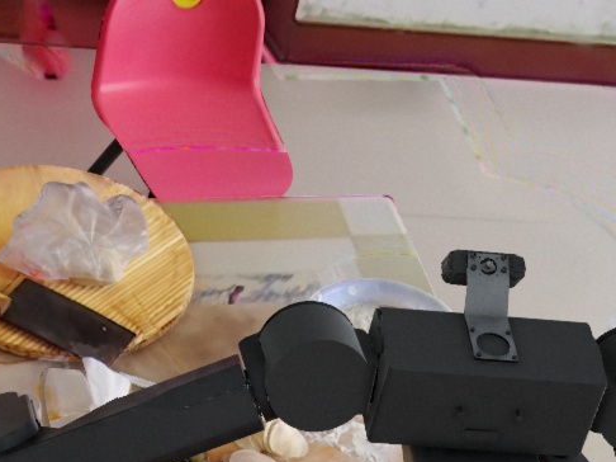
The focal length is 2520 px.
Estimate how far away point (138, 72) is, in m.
4.529
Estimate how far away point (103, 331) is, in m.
3.744
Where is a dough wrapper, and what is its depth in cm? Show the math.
Pixel: (287, 448)
Opposite edges: (271, 433), (306, 452)
Span in the image = √((306 - 271)² + (452 - 433)²) = 40 px
Physical span ≈ 6.0 cm
Distance = focal length · physical span / span in the image = 2520 · 6.0 / 40 = 378.0 cm
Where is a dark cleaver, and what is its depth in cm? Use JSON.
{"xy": [55, 324], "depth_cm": 373.4}
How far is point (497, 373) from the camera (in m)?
2.873
